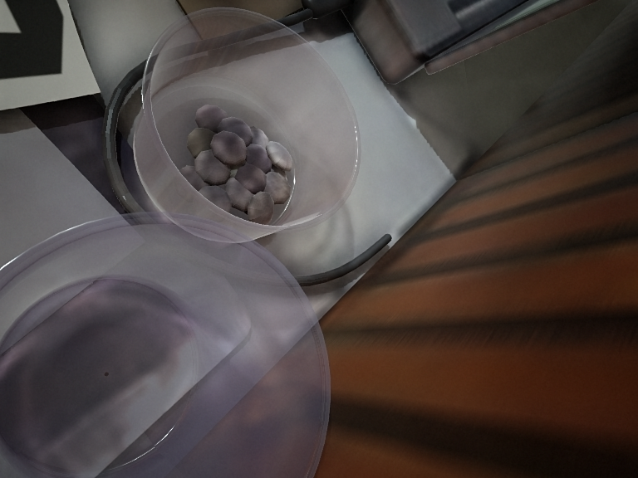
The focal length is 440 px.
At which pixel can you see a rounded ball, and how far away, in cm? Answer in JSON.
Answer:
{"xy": [203, 152], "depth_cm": 13.2}

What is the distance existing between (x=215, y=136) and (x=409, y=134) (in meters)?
0.095

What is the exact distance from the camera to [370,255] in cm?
16.1

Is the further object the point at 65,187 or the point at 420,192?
the point at 420,192

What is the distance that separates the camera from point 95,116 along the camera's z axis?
4.86 inches

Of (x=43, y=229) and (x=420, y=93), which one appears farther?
(x=420, y=93)

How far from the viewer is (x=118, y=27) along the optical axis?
13.5 centimetres

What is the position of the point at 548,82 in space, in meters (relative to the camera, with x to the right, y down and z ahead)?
(0.140, -0.095, 0.268)

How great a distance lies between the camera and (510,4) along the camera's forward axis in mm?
218

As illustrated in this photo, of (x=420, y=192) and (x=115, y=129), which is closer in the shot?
(x=115, y=129)

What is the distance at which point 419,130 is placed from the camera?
198 mm

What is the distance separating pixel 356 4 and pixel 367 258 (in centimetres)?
10.4

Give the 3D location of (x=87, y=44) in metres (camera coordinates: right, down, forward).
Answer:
(-0.068, -0.057, 0.129)

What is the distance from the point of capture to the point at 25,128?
0.113 metres

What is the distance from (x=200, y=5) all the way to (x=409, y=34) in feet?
0.259

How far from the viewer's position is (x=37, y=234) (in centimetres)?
11.0

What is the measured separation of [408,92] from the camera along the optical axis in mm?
199

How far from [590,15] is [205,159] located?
32.8 centimetres
